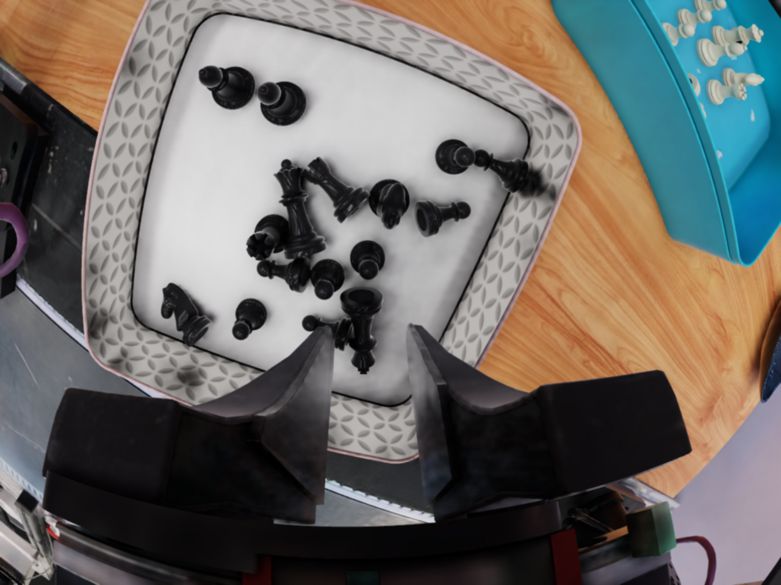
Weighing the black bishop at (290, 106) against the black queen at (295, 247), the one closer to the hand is the black queen.
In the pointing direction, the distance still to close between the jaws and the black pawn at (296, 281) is 20 mm.
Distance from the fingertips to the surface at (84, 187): 176 mm.
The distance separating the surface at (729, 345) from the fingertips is 354 mm.
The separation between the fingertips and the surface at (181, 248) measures 102 mm.
